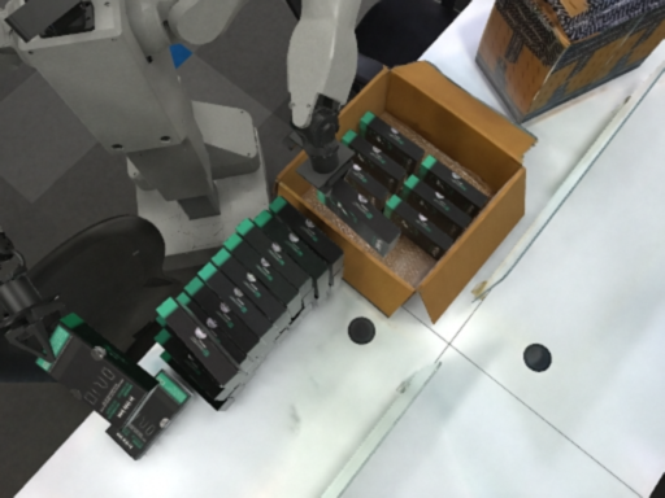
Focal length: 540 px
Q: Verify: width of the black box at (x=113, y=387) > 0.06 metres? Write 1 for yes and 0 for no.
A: 1
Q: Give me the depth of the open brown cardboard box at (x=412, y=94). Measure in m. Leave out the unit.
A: 1.47
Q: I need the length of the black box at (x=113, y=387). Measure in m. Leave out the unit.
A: 0.20
